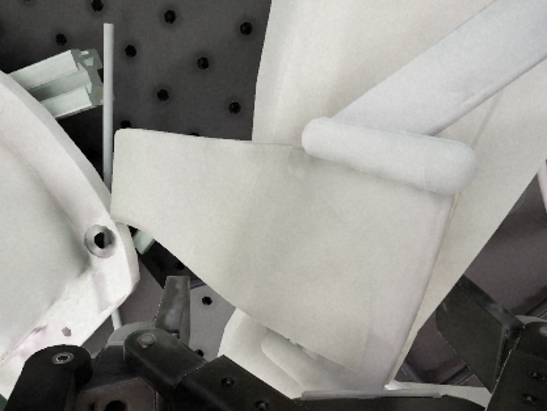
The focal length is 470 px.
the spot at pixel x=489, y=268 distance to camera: 249mm
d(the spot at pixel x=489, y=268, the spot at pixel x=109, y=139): 200mm
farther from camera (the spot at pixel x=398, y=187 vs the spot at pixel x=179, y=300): The spot at pixel x=179, y=300
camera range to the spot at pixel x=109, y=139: 209mm
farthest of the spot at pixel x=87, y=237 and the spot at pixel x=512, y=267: The spot at pixel x=512, y=267
